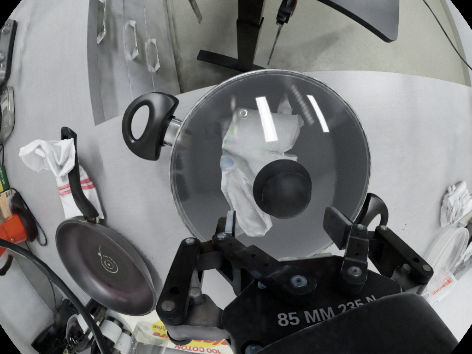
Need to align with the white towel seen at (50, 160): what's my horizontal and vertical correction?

left 297 mm / up 51 mm

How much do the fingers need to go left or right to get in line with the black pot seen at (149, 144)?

left 139 mm

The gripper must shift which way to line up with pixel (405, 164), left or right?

right

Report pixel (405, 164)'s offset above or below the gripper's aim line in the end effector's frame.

up 23 mm

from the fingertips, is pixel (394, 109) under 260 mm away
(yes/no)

no

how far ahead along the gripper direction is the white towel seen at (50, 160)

19 mm

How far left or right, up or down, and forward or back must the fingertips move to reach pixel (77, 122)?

left 381 mm / up 109 mm / forward 160 mm

